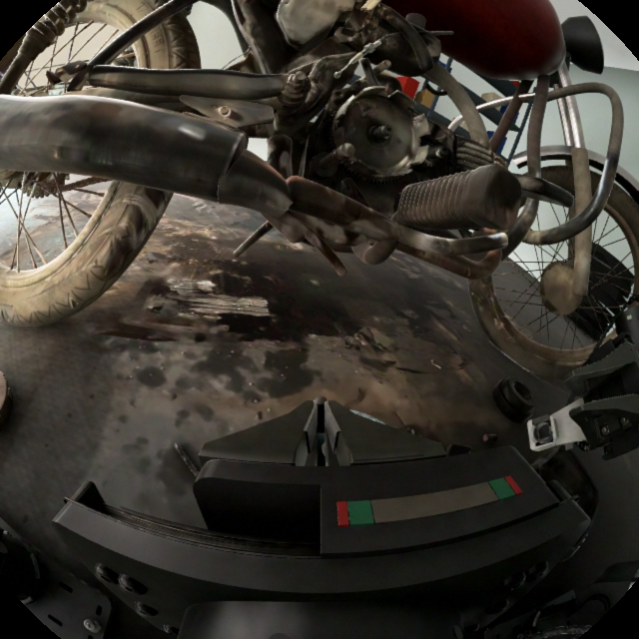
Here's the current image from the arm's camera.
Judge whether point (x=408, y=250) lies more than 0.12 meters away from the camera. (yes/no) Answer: yes
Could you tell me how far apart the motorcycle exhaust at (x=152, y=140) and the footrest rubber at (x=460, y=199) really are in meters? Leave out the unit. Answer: 0.212
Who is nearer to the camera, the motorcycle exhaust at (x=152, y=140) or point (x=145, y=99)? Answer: motorcycle exhaust at (x=152, y=140)
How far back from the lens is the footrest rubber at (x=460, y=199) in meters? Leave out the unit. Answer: 0.153
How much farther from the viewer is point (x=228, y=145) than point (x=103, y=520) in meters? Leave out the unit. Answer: 0.138
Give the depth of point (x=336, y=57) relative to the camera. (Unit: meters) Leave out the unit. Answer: 0.233
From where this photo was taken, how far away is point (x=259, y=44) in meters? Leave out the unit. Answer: 0.210
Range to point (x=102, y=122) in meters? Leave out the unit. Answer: 0.126
